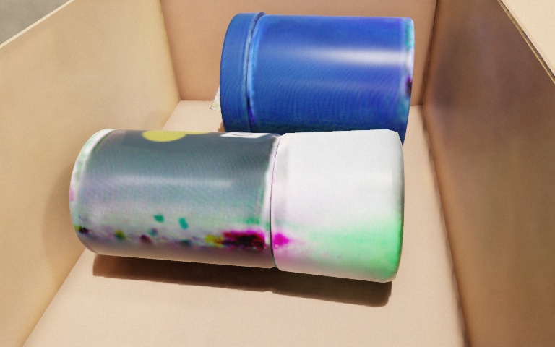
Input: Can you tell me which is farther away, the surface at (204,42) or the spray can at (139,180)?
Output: surface at (204,42)
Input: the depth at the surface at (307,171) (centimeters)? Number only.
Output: 18.1
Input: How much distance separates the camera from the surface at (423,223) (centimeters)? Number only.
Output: 24.2
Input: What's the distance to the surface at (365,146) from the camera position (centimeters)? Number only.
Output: 18.4
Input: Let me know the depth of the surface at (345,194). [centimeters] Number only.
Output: 17.5
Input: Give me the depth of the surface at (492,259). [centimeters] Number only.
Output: 16.4
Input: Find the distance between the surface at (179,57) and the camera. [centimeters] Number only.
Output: 34.7
